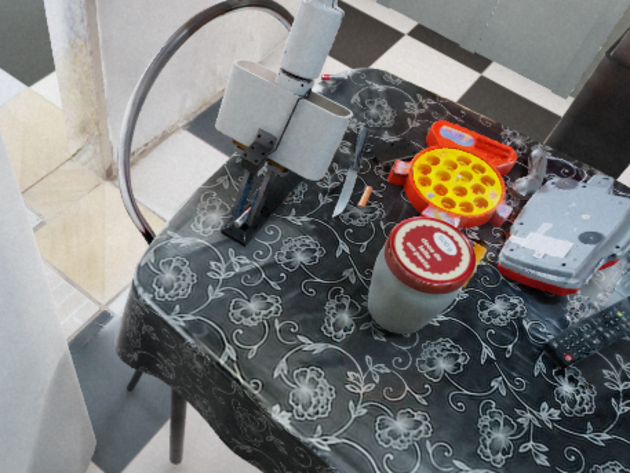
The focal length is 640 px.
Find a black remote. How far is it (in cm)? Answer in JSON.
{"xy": [570, 350], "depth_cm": 81.3}
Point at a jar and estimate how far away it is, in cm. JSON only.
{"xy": [392, 294], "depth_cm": 75.1}
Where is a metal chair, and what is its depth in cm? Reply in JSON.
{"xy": [186, 28], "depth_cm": 85.7}
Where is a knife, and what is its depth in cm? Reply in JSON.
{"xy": [353, 174], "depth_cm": 97.2}
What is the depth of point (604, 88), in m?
1.056
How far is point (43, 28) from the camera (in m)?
2.282
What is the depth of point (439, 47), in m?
2.433
